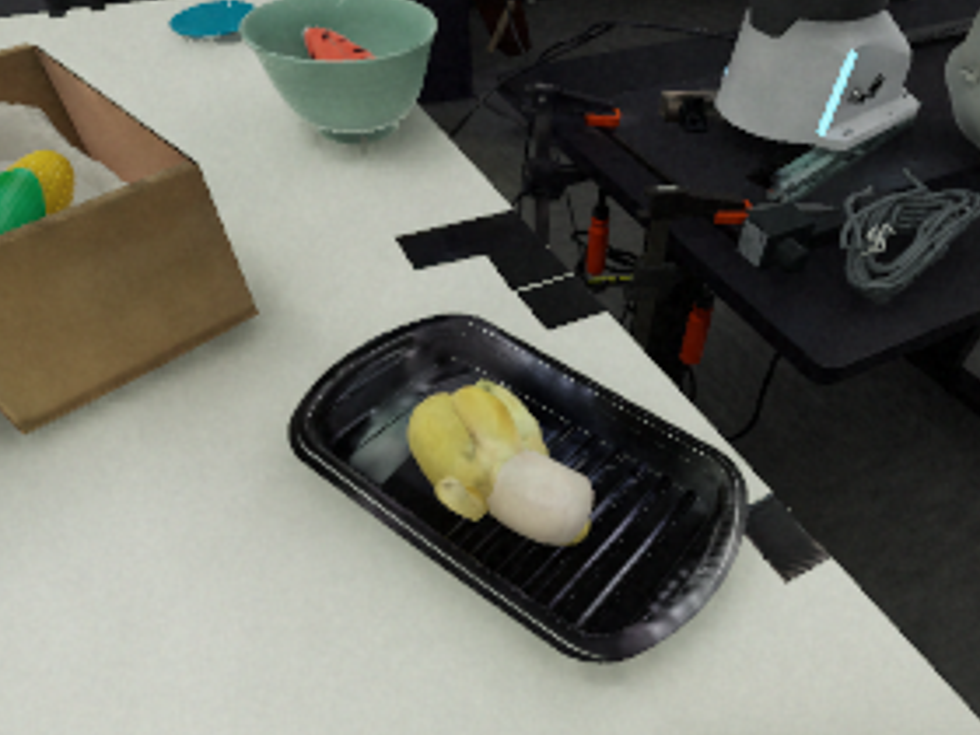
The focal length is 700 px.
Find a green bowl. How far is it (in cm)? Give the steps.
Location: (400, 68)
Opposite edges: (262, 66), (427, 66)
Size in the image = 427 − 262 = 165 px
Physical size ≈ 13.5 cm
Distance from the camera = focal length × physical size / size in the image = 700 × 13.5 / 165 = 57.3 cm
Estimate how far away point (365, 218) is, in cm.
58.0
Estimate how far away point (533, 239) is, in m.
0.571
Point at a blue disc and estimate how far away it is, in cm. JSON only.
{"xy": [215, 15], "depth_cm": 82.3}
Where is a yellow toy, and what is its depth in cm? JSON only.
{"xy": [456, 446], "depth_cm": 37.1}
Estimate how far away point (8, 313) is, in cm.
37.0
